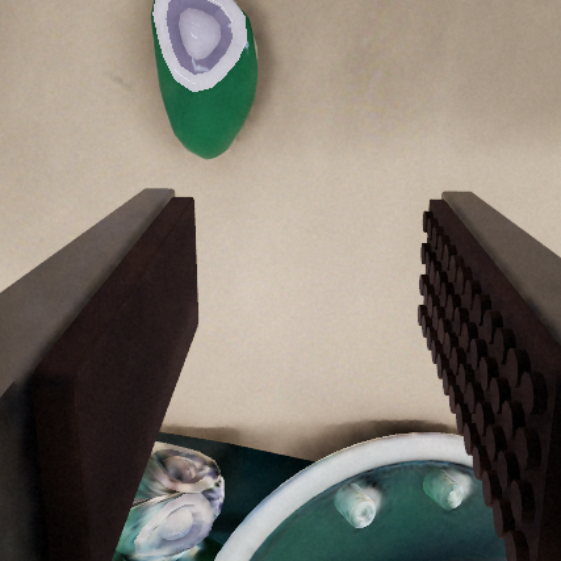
The side-to-side move that centers the gripper on point (37, 67) is 61 millimetres to the left.
Along where the gripper points, the separation between its tips and point (37, 67) is 64 millimetres.
